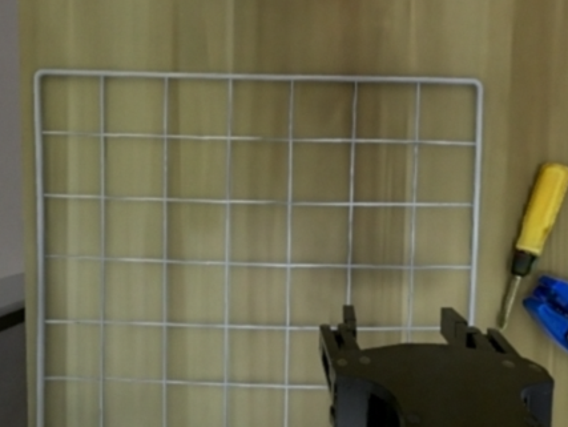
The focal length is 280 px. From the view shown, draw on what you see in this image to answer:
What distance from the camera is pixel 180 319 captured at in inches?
9.87

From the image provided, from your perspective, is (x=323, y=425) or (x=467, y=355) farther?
(x=323, y=425)

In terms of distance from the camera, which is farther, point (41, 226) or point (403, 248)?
point (41, 226)

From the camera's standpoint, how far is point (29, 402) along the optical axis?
10.93 inches

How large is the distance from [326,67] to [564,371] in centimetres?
31.3

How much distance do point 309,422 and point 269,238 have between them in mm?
154

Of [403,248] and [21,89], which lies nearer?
[403,248]

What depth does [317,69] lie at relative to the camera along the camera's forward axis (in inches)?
8.48

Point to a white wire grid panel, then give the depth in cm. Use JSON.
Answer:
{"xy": [37, 95], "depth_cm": 25.0}

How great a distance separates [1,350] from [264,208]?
0.308 metres

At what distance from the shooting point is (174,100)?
9.33 inches

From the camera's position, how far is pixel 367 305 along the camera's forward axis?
0.732 ft

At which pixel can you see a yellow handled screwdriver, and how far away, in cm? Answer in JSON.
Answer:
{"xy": [543, 222], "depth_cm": 17.9}

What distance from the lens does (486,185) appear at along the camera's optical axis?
19.9cm

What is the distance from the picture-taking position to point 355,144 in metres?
0.215

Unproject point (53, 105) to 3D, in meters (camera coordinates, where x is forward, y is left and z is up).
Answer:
(0.254, 0.175, 0.087)

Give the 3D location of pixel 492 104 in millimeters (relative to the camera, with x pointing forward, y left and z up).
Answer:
(193, -167, 87)

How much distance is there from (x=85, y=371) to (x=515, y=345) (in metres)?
0.350

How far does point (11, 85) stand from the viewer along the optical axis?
3.629 feet
